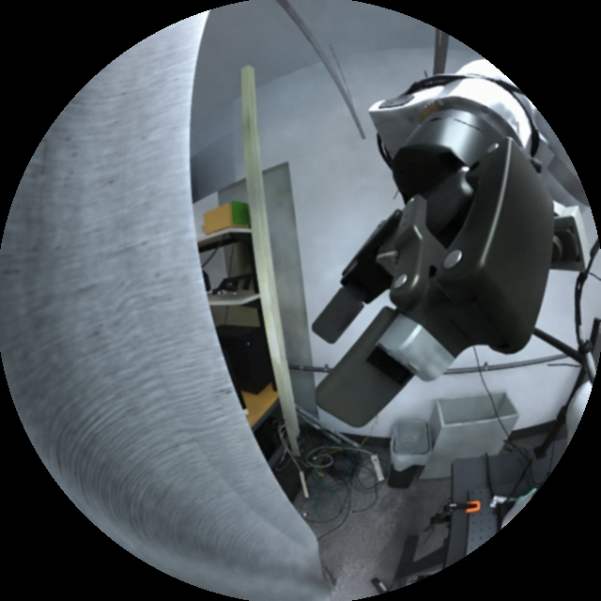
Question: I want to know how far pixel column 245, row 493 is from the camera.
Answer: Around 12.4cm

Question: I want to know how far the waste bin at pixel column 406, row 445 is from the camera.
Answer: Around 112.4cm

Question: I want to know how far pixel column 227, row 486 is from the camera.
Answer: Around 11.5cm

Question: I want to know how far pixel column 172, row 338 is from the camera.
Answer: Around 8.9cm

Question: I want to know how far pixel column 302, row 372 is from the camera.
Answer: Around 174.1cm

Question: I want to know how far pixel column 159, row 254 is from the camera.
Answer: Around 8.1cm

